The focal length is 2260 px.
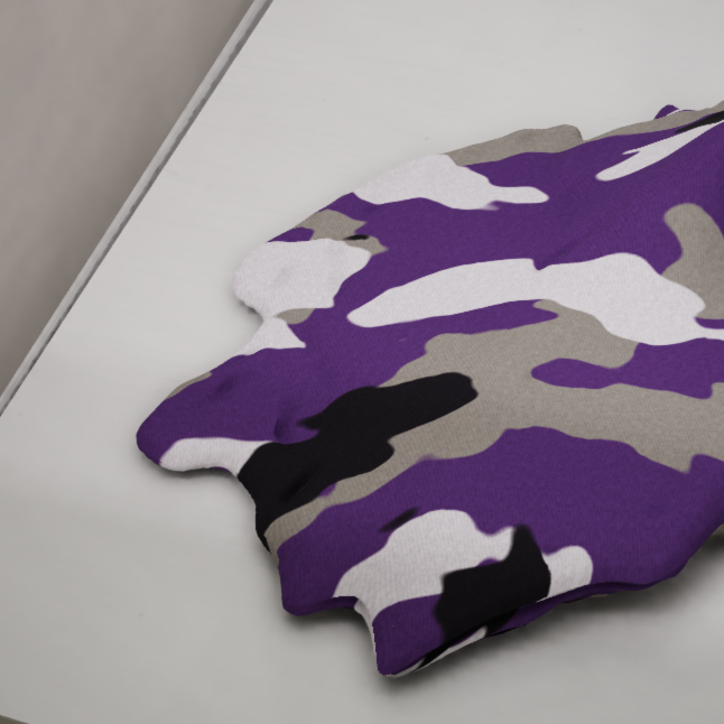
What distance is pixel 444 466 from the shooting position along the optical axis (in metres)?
1.008

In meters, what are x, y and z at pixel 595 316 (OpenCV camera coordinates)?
(0.108, -0.021, 1.042)

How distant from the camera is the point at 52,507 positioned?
1094mm

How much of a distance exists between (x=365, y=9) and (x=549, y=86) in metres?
0.132

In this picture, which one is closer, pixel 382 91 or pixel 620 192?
pixel 620 192

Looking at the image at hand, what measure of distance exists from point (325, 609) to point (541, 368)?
147mm

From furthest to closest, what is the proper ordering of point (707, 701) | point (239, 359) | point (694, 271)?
point (239, 359) → point (694, 271) → point (707, 701)

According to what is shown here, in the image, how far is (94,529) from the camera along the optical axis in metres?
1.079

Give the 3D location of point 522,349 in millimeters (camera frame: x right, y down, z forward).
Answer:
(74, -6, 1037)

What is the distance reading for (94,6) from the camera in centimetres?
119.9

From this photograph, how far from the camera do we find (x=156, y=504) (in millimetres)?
1081

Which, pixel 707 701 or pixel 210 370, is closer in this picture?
pixel 707 701

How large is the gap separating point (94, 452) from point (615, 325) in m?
0.266

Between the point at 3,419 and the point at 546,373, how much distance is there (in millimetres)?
287

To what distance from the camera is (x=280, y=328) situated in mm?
1118

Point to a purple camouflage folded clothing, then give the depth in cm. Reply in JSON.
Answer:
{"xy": [493, 319], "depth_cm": 105.9}

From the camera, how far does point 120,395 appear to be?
44.56 inches

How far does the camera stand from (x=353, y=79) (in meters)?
1.248
